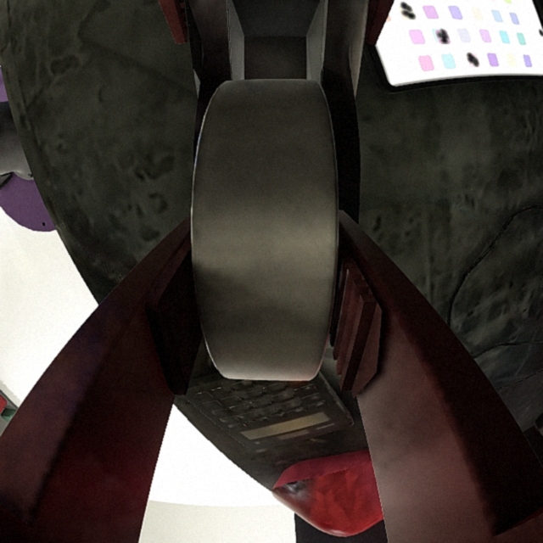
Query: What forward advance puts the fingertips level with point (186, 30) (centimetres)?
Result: 2.5 cm
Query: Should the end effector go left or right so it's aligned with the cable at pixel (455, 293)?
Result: right
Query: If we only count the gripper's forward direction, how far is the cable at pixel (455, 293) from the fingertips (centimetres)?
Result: 8.7 cm
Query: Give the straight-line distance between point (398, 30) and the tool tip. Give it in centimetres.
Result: 14.5 cm
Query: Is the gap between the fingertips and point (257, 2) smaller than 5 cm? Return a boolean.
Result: false
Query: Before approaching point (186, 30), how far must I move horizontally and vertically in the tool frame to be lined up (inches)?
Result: left 1.1 in; up 2.8 in
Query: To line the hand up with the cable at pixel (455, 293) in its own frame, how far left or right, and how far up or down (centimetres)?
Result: right 14.9 cm; down 7.6 cm
